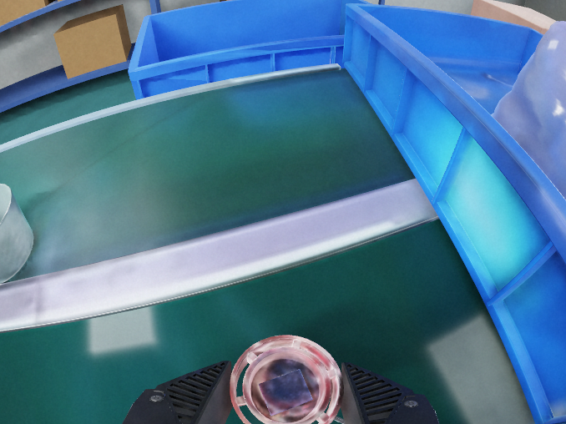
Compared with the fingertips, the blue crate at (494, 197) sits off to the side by 15 centimetres right.
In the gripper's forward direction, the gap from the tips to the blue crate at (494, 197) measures 4 centimetres.
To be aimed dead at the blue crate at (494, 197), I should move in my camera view up.
